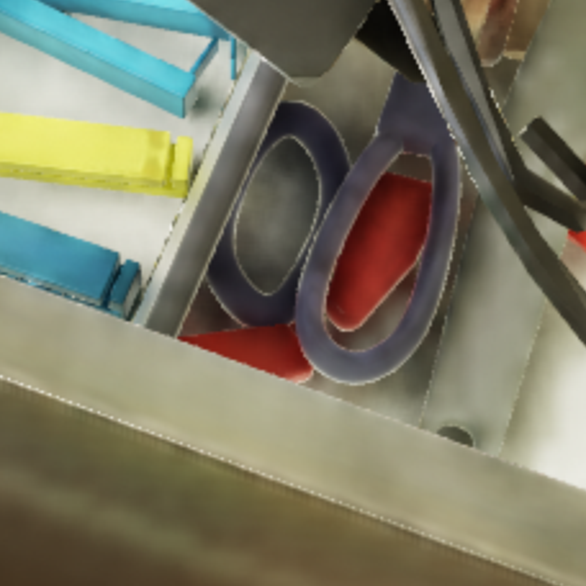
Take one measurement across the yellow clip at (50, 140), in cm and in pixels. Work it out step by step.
True size ≈ 1.4 cm
Opposite edges: (46, 181), (53, 118)
Apparent size = √((53 − 46)² + (181 − 118)²) = 63 px
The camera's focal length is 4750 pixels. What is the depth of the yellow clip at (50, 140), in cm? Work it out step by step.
Distance from the camera = focal length × true size / apparent size = 4750 × 1.4 / 63 = 105.6 cm
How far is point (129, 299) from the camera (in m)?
1.057
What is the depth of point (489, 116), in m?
0.850
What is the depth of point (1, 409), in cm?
90.4
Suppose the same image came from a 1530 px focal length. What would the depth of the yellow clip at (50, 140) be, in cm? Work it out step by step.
Distance from the camera = focal length × true size / apparent size = 1530 × 1.4 / 63 = 34.0 cm
